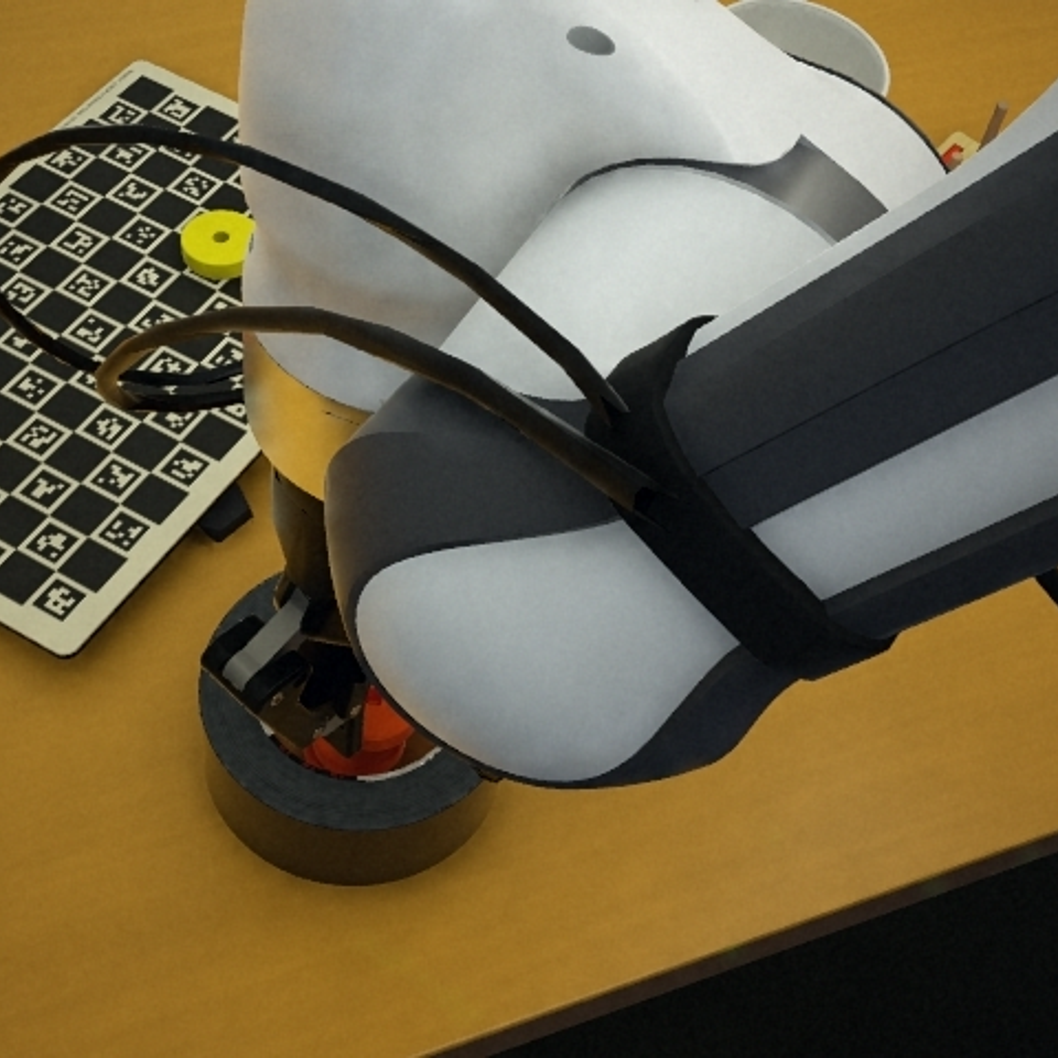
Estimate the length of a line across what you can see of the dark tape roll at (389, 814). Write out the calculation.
Real span ≈ 10.2 cm
Edge pixels: (202, 757), (464, 843)
Apparent span = √((464 − 202)² + (843 − 757)²) = 276 px
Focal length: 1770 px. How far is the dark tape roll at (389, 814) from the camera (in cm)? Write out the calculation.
Distance from the camera = focal length × real span ÷ apparent span = 1770 × 10.2 ÷ 276 = 65.4 cm
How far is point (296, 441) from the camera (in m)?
0.475
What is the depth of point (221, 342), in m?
0.784
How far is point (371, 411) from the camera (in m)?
0.452
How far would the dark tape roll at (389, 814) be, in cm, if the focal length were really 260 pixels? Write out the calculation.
Distance from the camera = focal length × real span ÷ apparent span = 260 × 10.2 ÷ 276 = 9.6 cm
